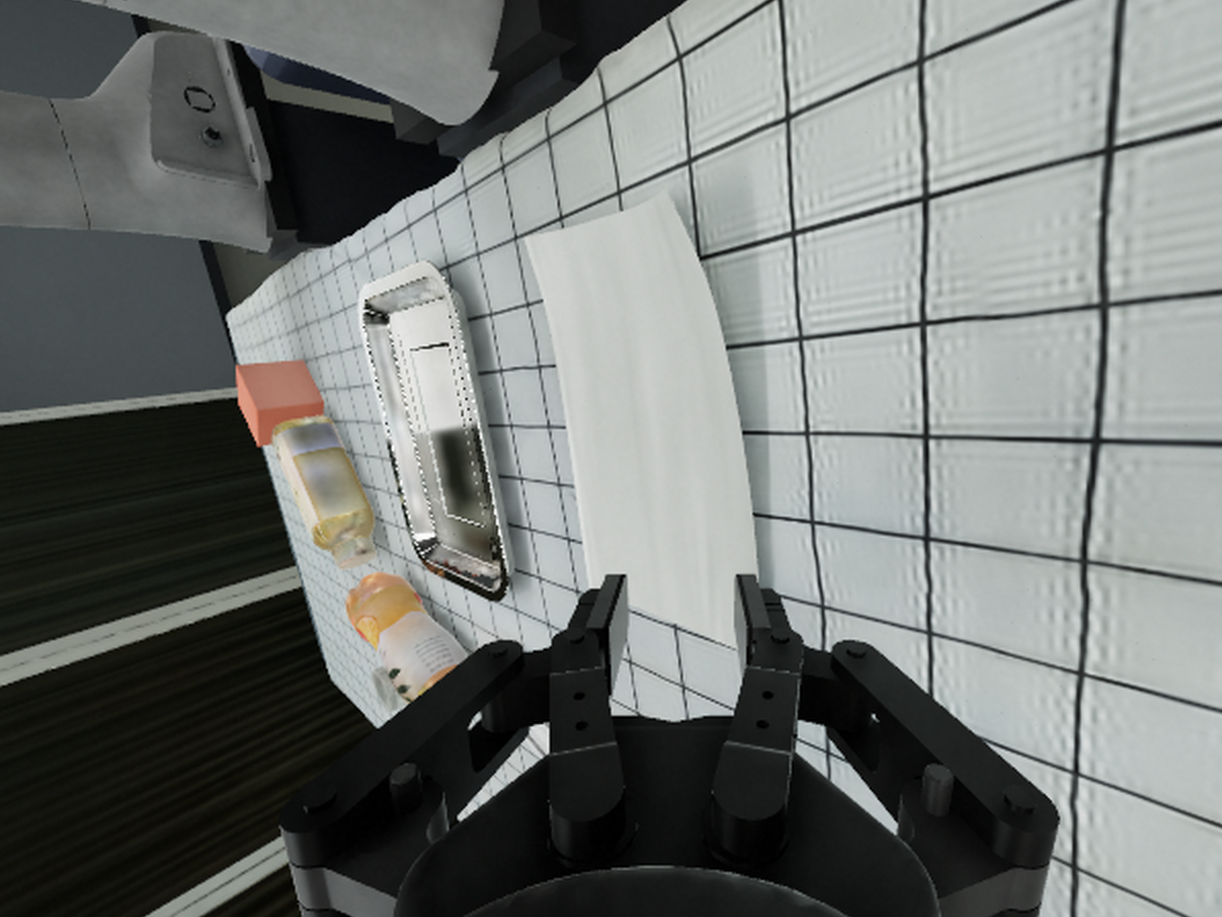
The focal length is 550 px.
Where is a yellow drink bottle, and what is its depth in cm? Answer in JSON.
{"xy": [337, 511], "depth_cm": 61.4}
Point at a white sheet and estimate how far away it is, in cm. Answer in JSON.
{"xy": [681, 530], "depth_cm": 29.0}
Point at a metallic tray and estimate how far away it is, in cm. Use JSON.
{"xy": [425, 308], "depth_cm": 43.0}
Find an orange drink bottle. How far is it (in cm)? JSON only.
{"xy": [386, 595], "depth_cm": 57.1}
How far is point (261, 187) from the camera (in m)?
0.575
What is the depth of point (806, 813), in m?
0.095
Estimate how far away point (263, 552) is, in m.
1.272
